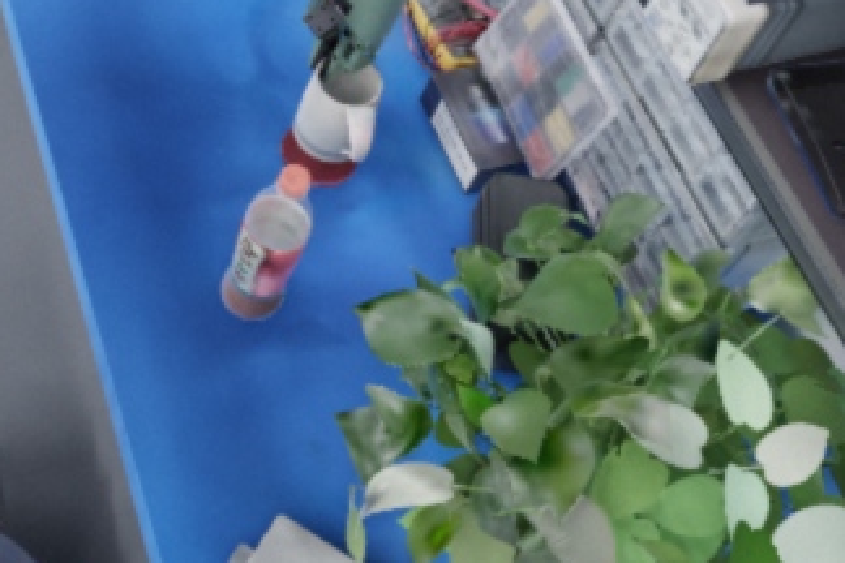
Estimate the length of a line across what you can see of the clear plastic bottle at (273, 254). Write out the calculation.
Real size ≈ 6.2 cm
Edge pixels: (237, 239), (297, 264)
Apparent size = √((297 - 237)² + (264 - 239)²) = 65 px
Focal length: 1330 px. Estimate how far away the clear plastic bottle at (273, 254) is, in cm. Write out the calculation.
Depth = focal length · real size / apparent size = 1330 · 6.2 / 65 = 126.9 cm
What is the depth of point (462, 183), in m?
1.535
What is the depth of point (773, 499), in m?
1.200
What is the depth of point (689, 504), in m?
1.118
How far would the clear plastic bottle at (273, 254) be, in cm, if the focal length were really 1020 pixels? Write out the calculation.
Depth = focal length · real size / apparent size = 1020 · 6.2 / 65 = 97.3 cm
